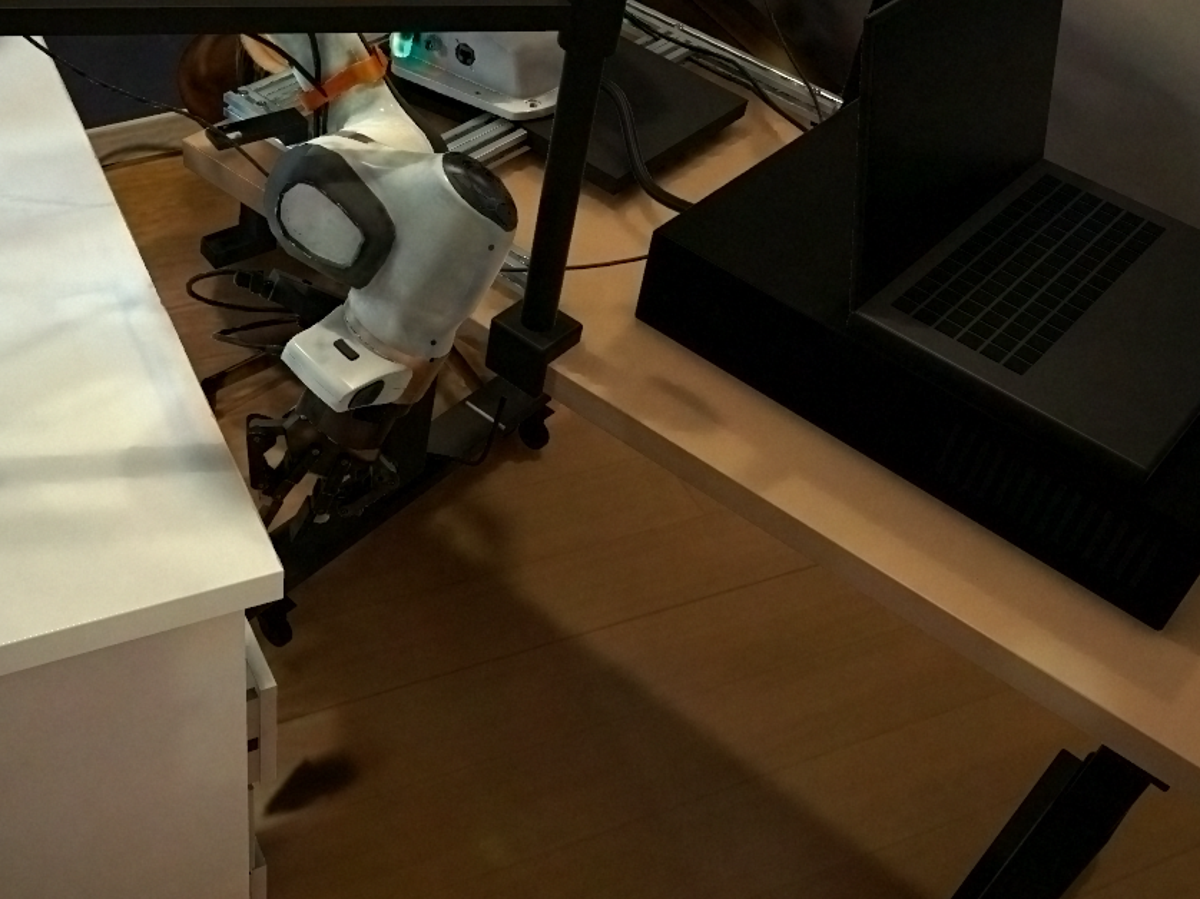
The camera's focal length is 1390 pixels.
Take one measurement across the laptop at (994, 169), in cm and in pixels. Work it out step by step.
Physical size ~ 37.6 cm
Edges: (894, 0), (1166, 456)
Size in pixels = sqrt((1166 - 894)**2 + (456 - 0)**2) = 531 px
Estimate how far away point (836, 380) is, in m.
1.097
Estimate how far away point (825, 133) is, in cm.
129.7
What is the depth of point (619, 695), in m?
1.849
